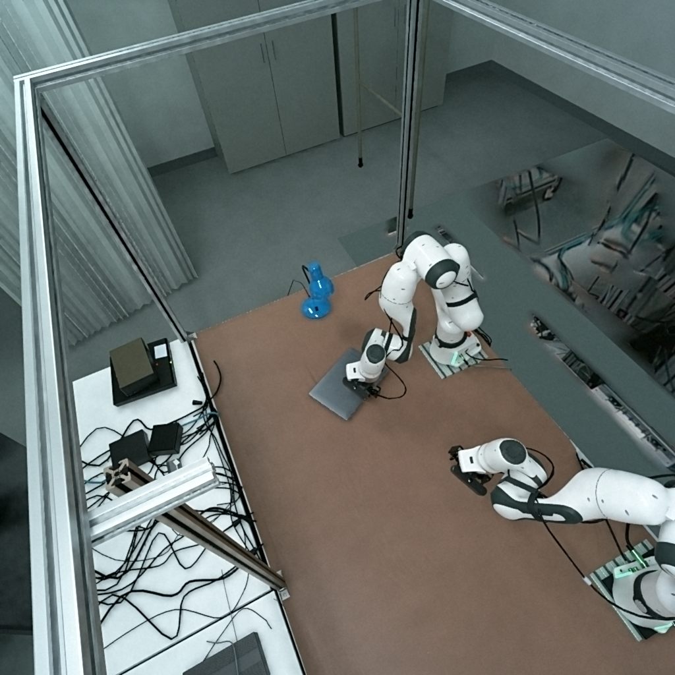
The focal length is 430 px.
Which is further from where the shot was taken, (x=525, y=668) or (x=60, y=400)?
(x=525, y=668)

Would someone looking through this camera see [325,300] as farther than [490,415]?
Yes

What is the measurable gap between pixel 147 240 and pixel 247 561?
2478 millimetres

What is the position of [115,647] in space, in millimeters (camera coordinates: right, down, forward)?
(-709, 991, 1359)

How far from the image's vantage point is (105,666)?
0.388 m

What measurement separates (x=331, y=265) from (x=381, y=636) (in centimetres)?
253.2

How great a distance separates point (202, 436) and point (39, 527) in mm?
1380

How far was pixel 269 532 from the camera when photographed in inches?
59.74

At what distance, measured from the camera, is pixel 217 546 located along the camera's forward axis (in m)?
0.824

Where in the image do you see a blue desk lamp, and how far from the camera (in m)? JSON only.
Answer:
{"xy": [321, 291], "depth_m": 1.826}

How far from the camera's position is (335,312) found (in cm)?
209.4

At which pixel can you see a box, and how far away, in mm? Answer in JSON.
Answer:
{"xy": [134, 352], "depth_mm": 1902}

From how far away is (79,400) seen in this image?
75.51 inches

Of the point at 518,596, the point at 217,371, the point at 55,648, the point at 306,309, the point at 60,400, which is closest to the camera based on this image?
the point at 55,648

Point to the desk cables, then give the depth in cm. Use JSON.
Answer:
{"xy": [154, 592], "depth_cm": 142.8}

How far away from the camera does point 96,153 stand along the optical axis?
2.376m

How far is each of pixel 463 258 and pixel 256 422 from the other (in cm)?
104.8

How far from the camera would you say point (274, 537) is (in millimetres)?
1506

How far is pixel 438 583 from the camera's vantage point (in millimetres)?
1388

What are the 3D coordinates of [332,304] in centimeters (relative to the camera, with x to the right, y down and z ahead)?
(-2.5, -16.7, 212.8)
